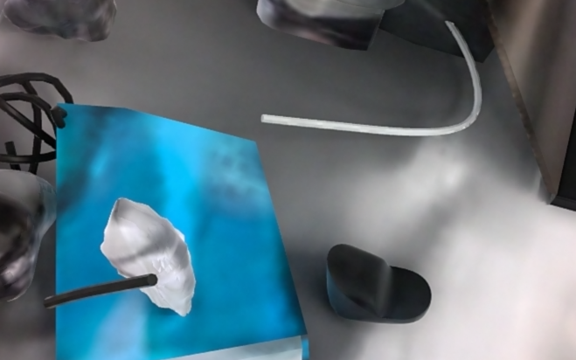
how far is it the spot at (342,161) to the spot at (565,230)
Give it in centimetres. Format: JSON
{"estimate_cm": 14.0}
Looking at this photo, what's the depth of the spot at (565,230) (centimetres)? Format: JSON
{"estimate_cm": 63.9}
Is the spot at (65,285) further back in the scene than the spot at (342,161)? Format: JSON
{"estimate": false}
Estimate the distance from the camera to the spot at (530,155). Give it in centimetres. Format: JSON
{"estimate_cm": 66.1}
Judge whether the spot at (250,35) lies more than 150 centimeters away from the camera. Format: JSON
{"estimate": false}
